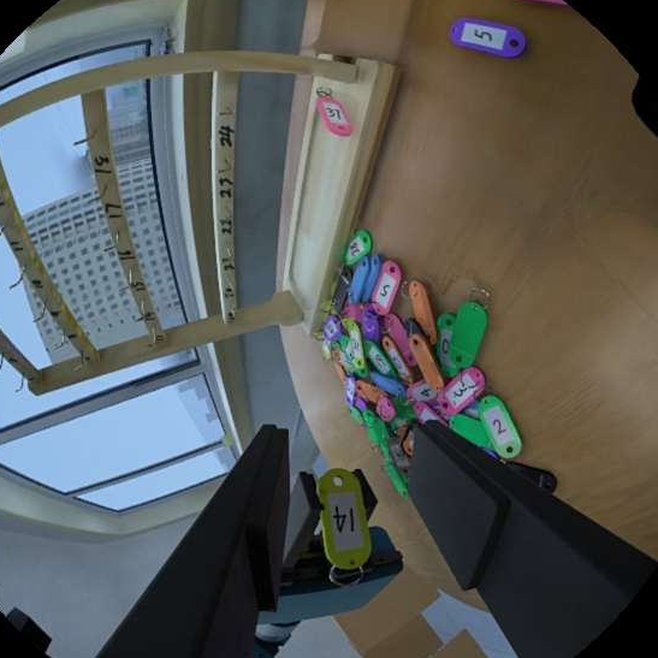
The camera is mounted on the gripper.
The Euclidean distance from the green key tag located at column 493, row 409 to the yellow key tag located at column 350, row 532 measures 12.6 centimetres.
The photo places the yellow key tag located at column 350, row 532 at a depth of 10.4 centimetres.
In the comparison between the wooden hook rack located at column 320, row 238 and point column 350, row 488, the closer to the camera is point column 350, row 488.
